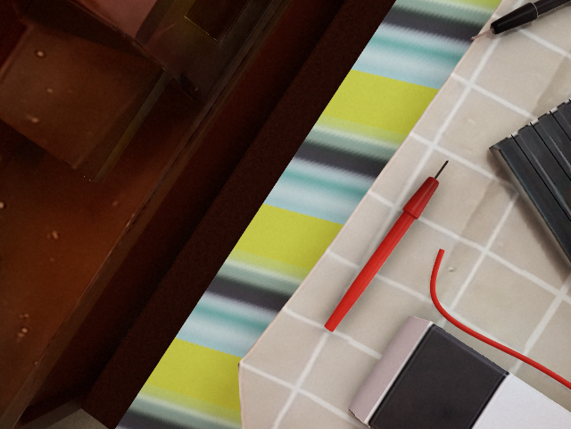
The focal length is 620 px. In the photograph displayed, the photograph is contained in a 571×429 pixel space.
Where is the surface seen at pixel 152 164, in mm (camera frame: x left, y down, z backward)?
(112, -42, -520)

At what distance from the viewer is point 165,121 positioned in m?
0.522

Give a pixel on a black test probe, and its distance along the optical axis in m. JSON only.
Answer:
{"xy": [496, 27], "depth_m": 0.331}

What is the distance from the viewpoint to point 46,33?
0.438 metres

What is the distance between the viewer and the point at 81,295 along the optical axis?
522mm

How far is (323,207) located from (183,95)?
15.8 cm

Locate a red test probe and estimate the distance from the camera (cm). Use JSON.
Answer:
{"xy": [346, 304], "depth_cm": 32.9}

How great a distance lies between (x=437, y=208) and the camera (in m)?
0.336

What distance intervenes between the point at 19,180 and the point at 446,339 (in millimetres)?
394

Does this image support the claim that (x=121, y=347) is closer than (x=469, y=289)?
No

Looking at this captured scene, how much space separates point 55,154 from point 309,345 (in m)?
0.227

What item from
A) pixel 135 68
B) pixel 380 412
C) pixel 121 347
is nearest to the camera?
pixel 380 412

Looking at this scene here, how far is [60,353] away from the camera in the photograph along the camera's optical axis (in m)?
0.560

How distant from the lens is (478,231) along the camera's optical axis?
33.3cm

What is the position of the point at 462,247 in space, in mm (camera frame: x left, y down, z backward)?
(-96, 18, -334)

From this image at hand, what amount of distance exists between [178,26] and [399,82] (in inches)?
9.24

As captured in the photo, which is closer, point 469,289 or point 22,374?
point 469,289

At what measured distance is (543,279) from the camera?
328 millimetres

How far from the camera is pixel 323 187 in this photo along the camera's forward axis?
0.560m
